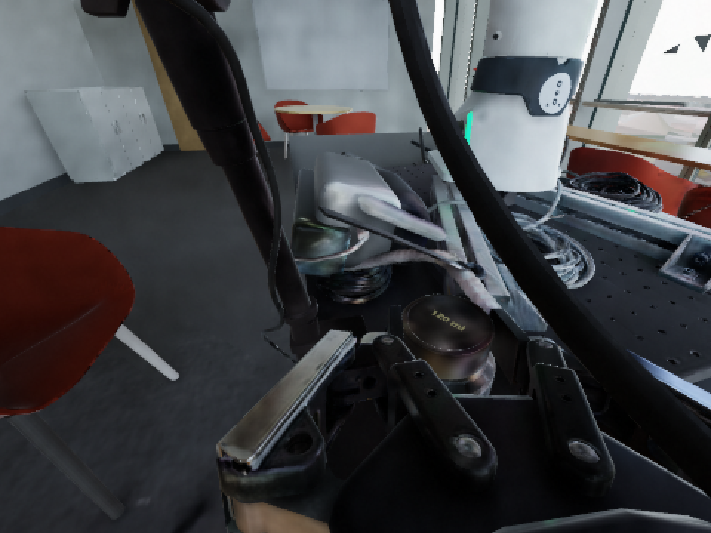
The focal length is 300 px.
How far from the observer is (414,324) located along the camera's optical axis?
6.00 inches

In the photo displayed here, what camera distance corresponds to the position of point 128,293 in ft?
3.540

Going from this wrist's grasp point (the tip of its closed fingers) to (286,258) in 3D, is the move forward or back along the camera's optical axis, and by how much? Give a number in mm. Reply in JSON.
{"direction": "forward", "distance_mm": 40}

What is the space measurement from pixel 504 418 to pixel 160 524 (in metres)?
1.202

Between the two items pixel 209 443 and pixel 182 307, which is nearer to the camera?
pixel 209 443

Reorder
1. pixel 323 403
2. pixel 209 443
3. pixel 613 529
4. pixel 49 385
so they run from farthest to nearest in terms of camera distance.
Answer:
pixel 209 443 > pixel 49 385 > pixel 323 403 > pixel 613 529

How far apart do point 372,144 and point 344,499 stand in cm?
104.4

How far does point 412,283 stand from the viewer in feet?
1.065

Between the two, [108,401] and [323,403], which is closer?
[323,403]

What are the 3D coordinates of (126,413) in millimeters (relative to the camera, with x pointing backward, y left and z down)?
(-1216, 813, 535)

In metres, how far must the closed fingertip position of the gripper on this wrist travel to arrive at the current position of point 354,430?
0.092

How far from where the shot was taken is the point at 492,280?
231mm

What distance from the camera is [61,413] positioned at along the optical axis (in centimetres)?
124.1

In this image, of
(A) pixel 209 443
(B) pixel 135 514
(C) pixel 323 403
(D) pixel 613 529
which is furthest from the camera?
(A) pixel 209 443

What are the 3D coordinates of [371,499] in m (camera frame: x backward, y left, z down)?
(-0.062, -0.004, 0.047)

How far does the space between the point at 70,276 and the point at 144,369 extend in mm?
501

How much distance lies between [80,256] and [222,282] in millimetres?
868

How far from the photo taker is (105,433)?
45.61 inches

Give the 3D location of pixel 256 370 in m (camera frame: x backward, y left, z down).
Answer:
(-1.337, 0.396, 0.438)

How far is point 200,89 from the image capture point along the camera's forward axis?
141 millimetres

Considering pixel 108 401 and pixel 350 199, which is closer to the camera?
pixel 350 199

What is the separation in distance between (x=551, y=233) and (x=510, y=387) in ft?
0.698

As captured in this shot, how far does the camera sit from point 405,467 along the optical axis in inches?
2.69

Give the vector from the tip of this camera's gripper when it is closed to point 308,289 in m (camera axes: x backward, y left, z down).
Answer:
(-0.161, 0.095, -0.007)

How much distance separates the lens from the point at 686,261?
288 millimetres

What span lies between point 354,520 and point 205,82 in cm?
16.4

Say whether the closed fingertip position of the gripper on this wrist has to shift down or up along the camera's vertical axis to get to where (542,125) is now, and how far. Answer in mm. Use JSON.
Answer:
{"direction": "up", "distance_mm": 194}
